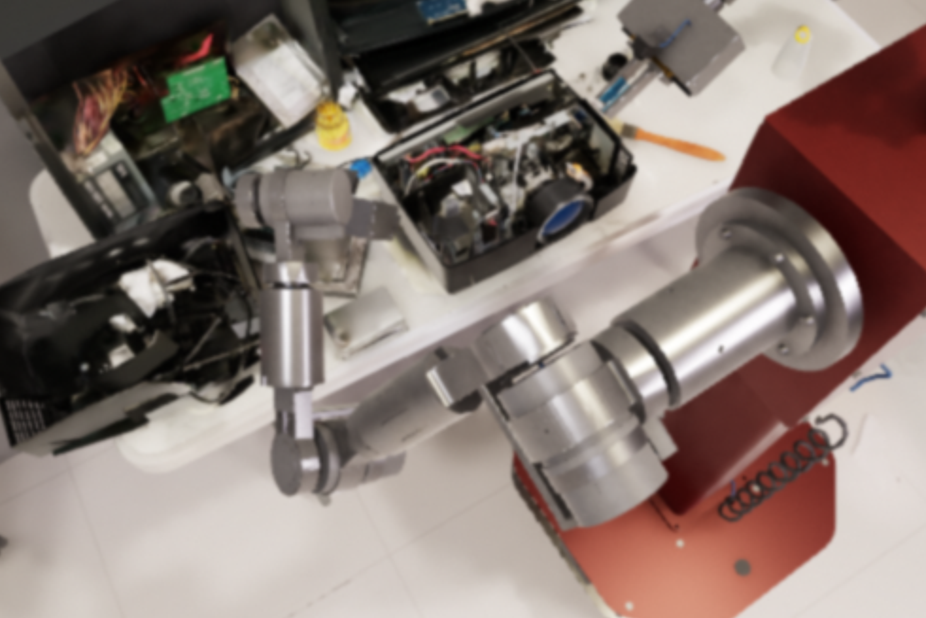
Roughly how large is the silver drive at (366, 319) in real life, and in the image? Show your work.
Actual size ≈ 10.1 cm
Edge pixels: (330, 338), (396, 305)
Size in pixels = √((396 - 330)² + (338 - 305)²) = 74 px
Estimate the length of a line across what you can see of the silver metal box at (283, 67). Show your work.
Actual size ≈ 10.4 cm
Edge pixels: (253, 93), (303, 51)
Size in pixels = √((303 - 253)² + (93 - 51)²) = 65 px
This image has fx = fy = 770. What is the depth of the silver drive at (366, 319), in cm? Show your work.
Depth = focal length × actual size / size in pixels = 770 × 10.1 / 74 = 105.1 cm
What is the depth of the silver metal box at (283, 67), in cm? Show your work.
Depth = focal length × actual size / size in pixels = 770 × 10.4 / 65 = 123.2 cm
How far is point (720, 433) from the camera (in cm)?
103.1
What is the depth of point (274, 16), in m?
1.217
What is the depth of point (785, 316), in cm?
56.5
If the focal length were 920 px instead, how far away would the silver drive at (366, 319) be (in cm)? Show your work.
Depth = focal length × actual size / size in pixels = 920 × 10.1 / 74 = 125.6 cm
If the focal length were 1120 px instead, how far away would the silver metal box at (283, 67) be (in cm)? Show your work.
Depth = focal length × actual size / size in pixels = 1120 × 10.4 / 65 = 179.2 cm
